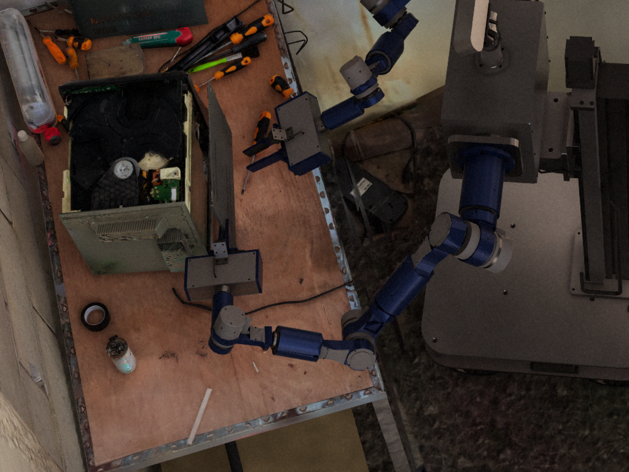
From where this photo was taken, how far away is the small bottle @ column 33, row 152 (centimeters)? Answer: 461 cm
Between the small bottle @ column 33, row 152 and the white emergency lamp @ column 24, row 87, what's the distance (centimeters)? Answer: 15 cm
Does the grey vented side panel @ column 225, row 209 or the spot at column 291, row 58 sit farther from the camera? Answer: the spot at column 291, row 58
What's the camera's distance to the white emergency lamp @ column 24, row 87 (centimeters)? Answer: 465 cm
what depth is the black plastic tray @ column 210, row 46 at
Give it in centimeters. Answer: 472 cm
